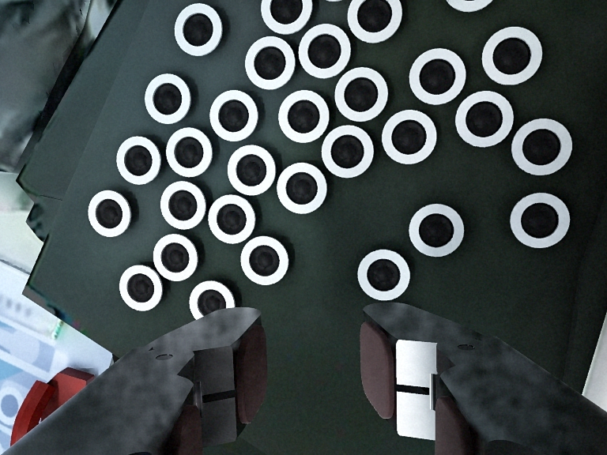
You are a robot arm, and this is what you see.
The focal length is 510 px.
> how far is the surface at (87, 39) from the surface at (223, 92) in real life
(Unit: metres)
0.11 m
> How far off is the surface at (186, 137) from whoever took this picture? (Unit: metres)
0.28 m
> the depth at the surface at (87, 39)? (Unit: metres)
0.33 m
